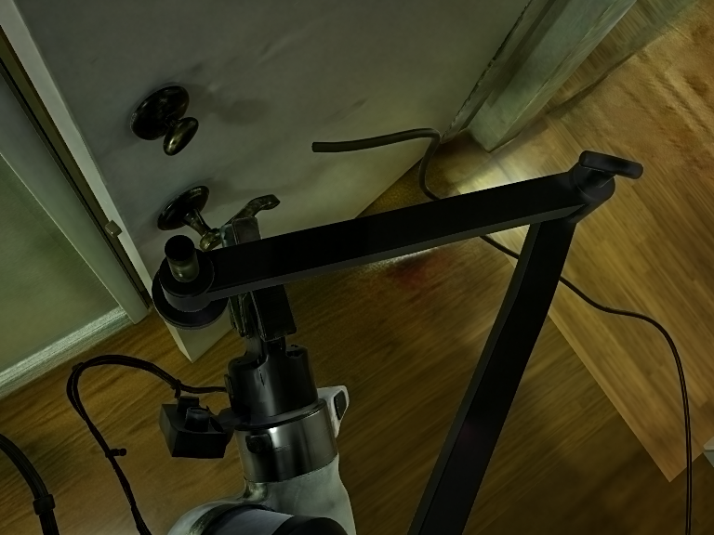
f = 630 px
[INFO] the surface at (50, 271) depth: 1.03m
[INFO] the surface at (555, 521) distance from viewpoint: 1.58m
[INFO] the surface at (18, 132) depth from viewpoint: 0.66m
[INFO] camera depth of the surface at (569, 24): 1.35m
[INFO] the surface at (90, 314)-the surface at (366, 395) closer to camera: The surface at (90, 314)
